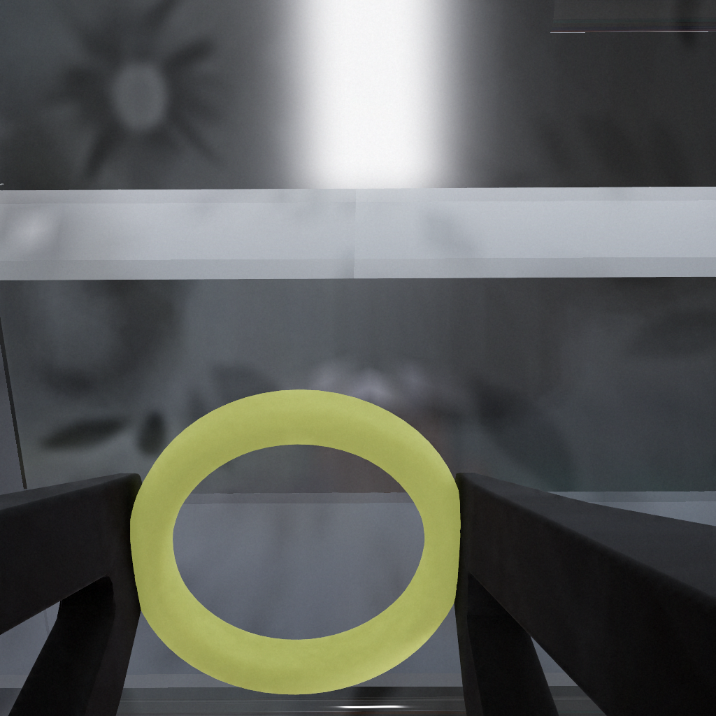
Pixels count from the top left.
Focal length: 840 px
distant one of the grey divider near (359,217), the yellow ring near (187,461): grey divider
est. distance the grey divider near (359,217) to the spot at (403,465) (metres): 0.053
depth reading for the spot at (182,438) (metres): 0.094
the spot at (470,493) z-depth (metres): 0.088
